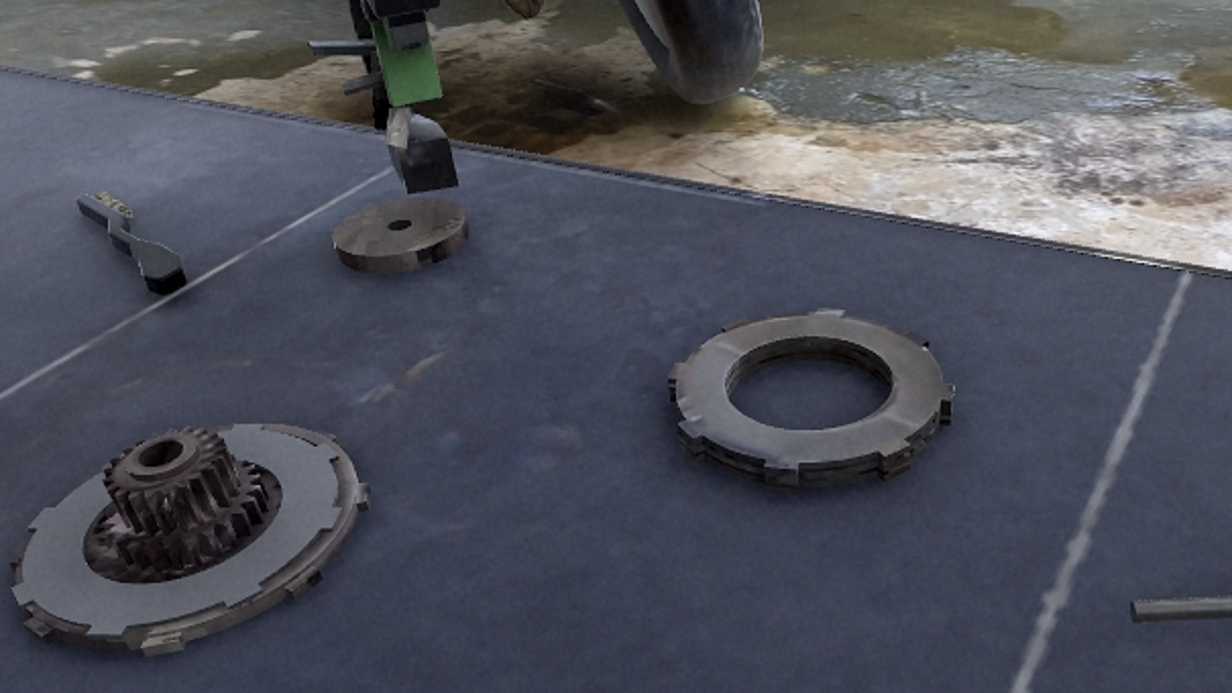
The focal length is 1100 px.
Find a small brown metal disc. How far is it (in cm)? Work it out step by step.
Position in the image: (392, 243)
Edge pixels: (336, 251), (465, 218)
Size in pixels = √((465 − 336)² + (251 − 218)²) = 133 px
Real size ≈ 6.3 cm
Distance = focal length × real size / size in pixels = 1100 × 6.3 / 133 = 52.1 cm
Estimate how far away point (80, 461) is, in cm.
41.5
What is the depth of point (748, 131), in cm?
108.8
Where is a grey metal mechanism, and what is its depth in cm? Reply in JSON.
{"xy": [432, 168], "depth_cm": 52.0}
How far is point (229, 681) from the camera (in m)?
0.323
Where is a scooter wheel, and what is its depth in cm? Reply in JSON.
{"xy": [673, 9], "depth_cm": 91.0}
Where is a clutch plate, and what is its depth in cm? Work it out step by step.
Position in the image: (909, 359)
Edge pixels: (678, 408), (942, 373)
Size in pixels = √((942 − 678)² + (408 − 373)²) = 266 px
Real size ≈ 9.8 cm
Distance = focal length × real size / size in pixels = 1100 × 9.8 / 266 = 40.5 cm
